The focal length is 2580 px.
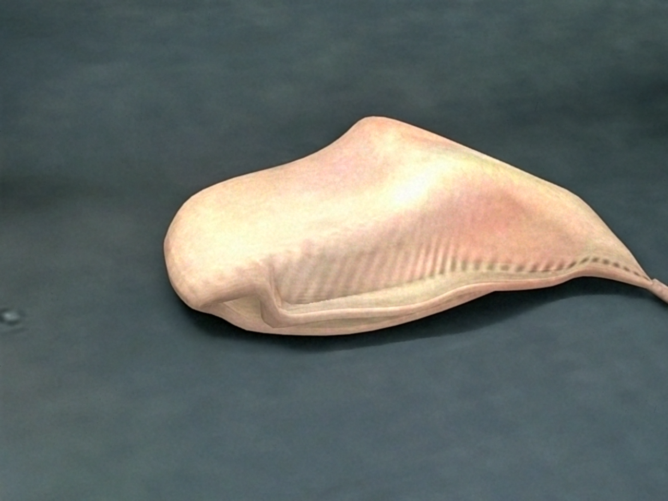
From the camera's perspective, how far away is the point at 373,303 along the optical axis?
0.932 m

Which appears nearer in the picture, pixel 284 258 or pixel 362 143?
pixel 284 258

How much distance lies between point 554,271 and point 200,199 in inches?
5.31

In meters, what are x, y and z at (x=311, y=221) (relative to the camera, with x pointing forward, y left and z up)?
(0.936, 0.008, 0.011)

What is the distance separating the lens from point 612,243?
0.967 metres

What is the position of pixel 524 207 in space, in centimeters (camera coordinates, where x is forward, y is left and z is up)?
(95.7, -7.1, 1.6)

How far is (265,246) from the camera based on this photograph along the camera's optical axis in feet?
3.029

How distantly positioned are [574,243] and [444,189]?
0.187ft

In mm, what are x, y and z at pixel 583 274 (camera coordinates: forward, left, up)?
(962, -93, -9)

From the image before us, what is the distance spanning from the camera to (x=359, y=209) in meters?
0.942

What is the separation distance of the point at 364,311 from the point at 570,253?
0.087 meters

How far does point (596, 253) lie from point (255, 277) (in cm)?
13.4

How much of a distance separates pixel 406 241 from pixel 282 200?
50mm

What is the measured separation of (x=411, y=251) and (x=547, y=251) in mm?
53

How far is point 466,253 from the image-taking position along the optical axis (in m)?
0.950

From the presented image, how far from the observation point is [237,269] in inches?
36.35

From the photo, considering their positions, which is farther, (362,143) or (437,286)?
(362,143)

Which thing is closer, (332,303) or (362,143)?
(332,303)

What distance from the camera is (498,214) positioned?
953mm

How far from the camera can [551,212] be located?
960mm

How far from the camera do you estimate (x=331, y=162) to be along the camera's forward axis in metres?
0.996
